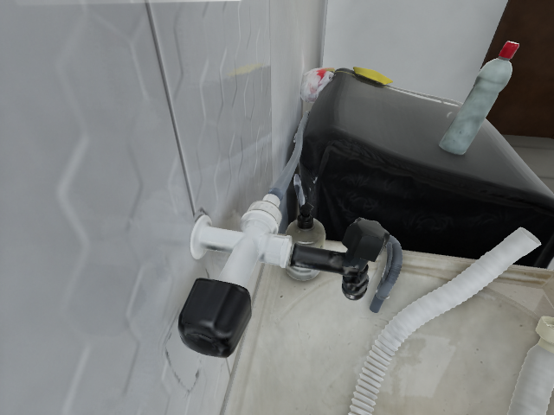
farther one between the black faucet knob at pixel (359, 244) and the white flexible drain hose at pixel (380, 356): the white flexible drain hose
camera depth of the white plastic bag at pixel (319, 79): 995 millimetres
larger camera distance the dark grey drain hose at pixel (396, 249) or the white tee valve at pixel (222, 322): the dark grey drain hose
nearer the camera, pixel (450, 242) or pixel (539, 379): pixel (539, 379)
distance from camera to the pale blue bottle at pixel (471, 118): 660 millimetres
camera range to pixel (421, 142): 733 millimetres
